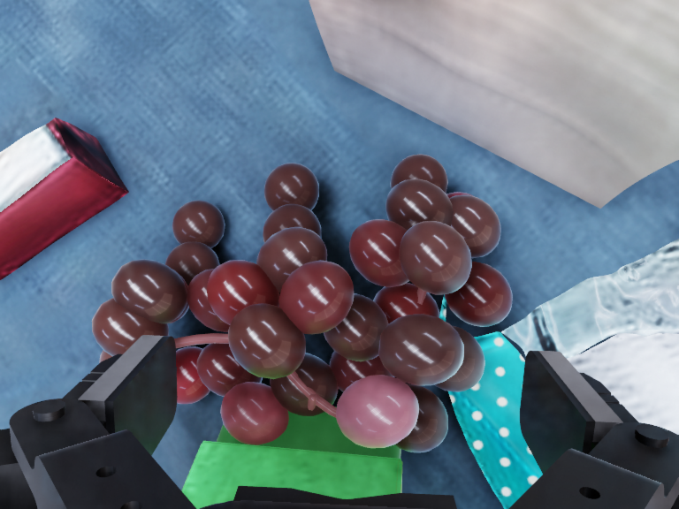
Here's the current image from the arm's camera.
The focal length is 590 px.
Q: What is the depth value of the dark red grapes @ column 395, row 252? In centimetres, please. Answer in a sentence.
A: The dark red grapes @ column 395, row 252 appears at a camera distance of 16.8 cm.
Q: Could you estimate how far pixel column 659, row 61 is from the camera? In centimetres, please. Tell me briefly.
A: Pixel column 659, row 61 is at a depth of 11.8 cm.
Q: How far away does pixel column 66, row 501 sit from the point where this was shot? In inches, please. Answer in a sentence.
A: From where the picture was taken, pixel column 66, row 501 is about 2.7 in away.
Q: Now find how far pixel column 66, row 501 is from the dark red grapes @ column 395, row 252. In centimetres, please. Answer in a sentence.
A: The distance of the dark red grapes @ column 395, row 252 from pixel column 66, row 501 is about 11.4 cm.
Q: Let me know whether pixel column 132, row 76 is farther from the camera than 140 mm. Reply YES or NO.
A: YES
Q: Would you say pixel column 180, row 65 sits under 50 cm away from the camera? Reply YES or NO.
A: YES
